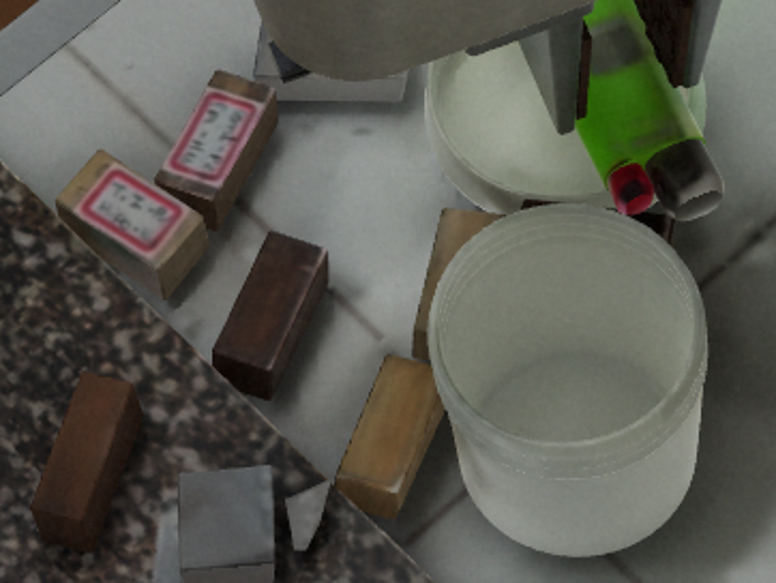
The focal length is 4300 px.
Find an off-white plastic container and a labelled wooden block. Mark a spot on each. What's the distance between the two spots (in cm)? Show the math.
Off-white plastic container: at (605, 397), depth ~ 91.4 cm
Labelled wooden block: at (101, 196), depth ~ 92.8 cm
Difference across the image ~ 11.7 cm
Depth difference = 92.8 - 91.4 = 1.4 cm
Straight-line distance = sqrt(difference across the image**2 + depth difference**2) = sqrt(11.7**2 + 1.4**2) = 11.8 cm
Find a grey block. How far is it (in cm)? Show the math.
Pixel: (232, 554)
Edge pixels: (178, 524), (274, 524)
Size in the image = 274 - 178 = 96 px
Real size ~ 2.0 cm
Distance = focal length * real size / size in the image = 4300 * 2.0 / 96 = 89.6 cm
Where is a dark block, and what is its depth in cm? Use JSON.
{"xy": [254, 356], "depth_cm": 90.5}
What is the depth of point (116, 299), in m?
0.92
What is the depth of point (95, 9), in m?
0.97
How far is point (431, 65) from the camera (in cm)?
94.1
